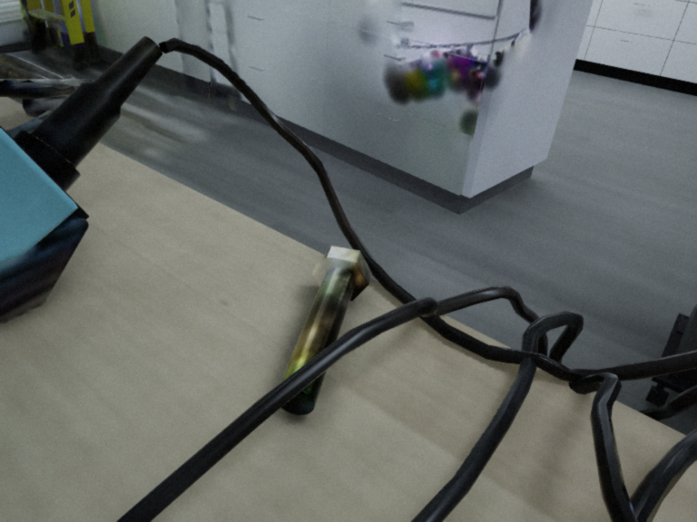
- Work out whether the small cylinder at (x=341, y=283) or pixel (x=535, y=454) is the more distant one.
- the small cylinder at (x=341, y=283)
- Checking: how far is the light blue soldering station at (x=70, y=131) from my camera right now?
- around 165 millimeters
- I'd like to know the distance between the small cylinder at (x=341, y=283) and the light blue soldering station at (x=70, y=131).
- around 98 millimeters
